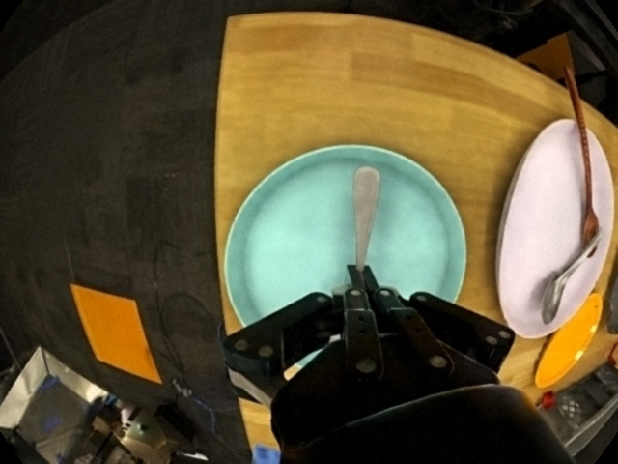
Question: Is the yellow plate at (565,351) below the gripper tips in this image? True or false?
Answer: True

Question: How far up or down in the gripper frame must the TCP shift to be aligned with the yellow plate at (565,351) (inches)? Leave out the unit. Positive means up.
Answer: -6.7

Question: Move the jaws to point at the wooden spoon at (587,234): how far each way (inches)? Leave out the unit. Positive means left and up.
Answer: [-12.5, +1.0]

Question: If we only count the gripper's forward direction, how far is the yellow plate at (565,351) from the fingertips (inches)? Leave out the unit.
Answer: 0.7

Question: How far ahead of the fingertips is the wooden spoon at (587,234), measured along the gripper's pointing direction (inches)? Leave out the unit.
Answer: 0.9

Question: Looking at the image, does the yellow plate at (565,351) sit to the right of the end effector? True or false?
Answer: True

